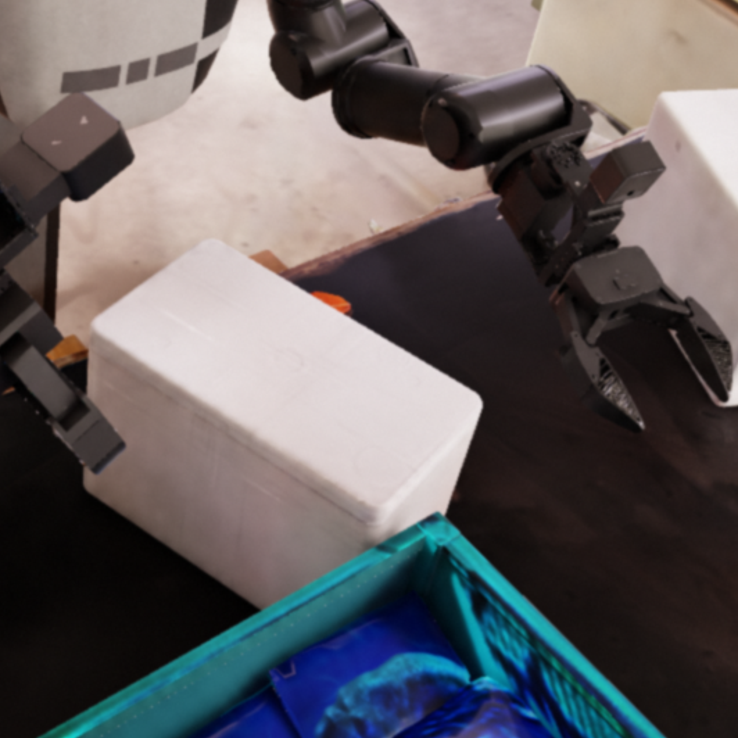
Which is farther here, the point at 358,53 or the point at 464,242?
the point at 464,242

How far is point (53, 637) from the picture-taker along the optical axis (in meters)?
1.193

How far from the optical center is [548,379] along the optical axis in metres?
1.508

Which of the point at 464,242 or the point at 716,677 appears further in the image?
the point at 464,242

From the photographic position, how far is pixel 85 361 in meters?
1.418

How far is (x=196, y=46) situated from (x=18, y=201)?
0.538 metres

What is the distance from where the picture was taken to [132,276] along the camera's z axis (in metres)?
2.727

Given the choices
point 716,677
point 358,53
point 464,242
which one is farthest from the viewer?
point 464,242

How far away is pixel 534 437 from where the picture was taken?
144.6 centimetres

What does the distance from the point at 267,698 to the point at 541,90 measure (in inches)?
24.25

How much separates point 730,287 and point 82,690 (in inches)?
28.80

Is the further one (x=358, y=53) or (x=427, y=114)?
(x=358, y=53)

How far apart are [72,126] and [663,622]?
0.730 m

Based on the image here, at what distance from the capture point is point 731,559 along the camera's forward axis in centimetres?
137.8

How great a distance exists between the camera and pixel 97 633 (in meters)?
1.203

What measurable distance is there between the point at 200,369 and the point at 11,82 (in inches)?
12.21

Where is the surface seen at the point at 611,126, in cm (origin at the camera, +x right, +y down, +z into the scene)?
(40.6, -40.6, 249.2)

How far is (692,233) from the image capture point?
59.95 inches

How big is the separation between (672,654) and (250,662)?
42.0 cm

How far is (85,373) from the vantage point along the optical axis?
140.3cm

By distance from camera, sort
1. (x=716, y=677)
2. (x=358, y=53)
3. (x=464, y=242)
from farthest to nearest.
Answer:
(x=464, y=242) > (x=358, y=53) > (x=716, y=677)

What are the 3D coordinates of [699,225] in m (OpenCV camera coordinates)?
(0.336, -0.146, 1.509)

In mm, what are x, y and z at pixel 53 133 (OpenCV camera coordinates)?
(-178, -132, 837)
